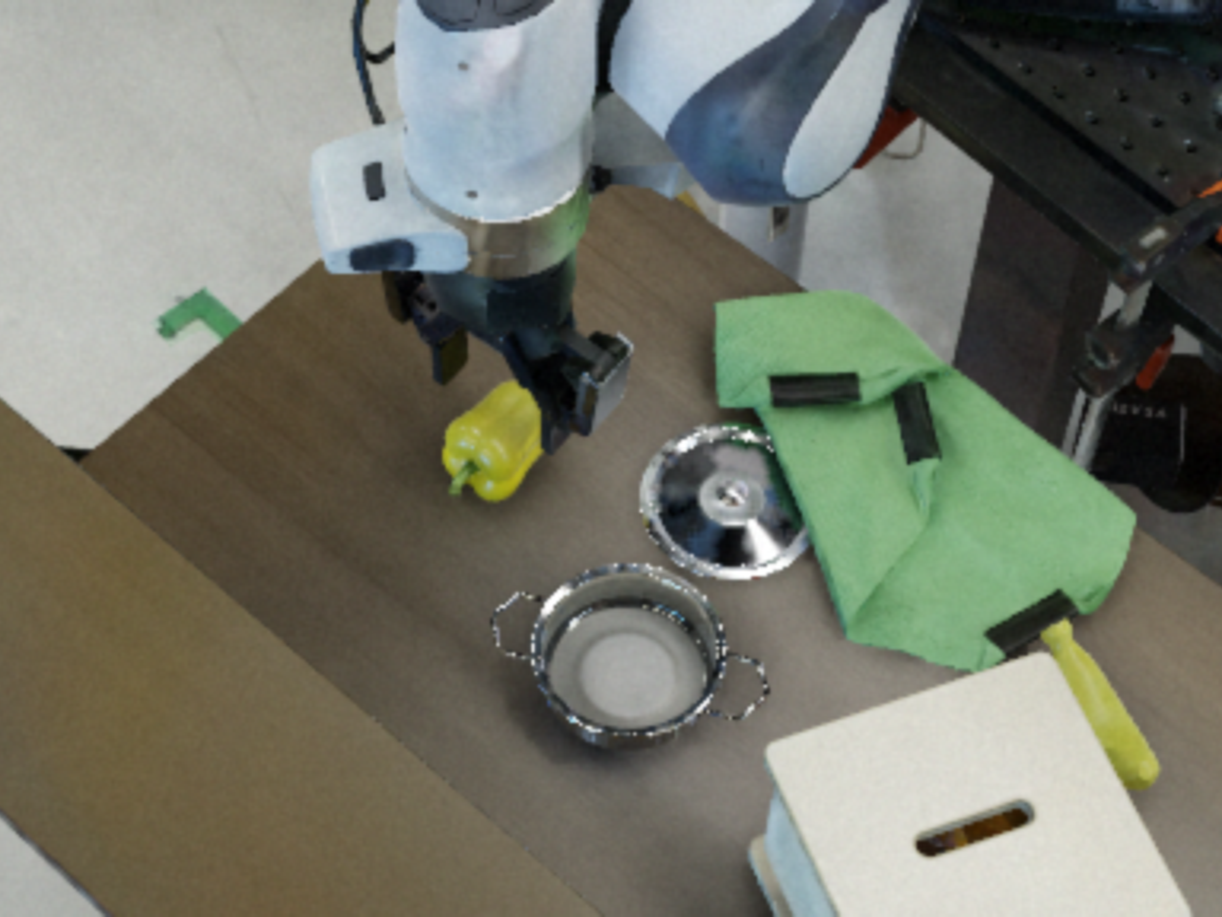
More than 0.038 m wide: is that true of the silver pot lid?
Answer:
yes
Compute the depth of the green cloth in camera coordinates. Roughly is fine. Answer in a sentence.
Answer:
The green cloth lies at roughly 1.4 m from the camera.
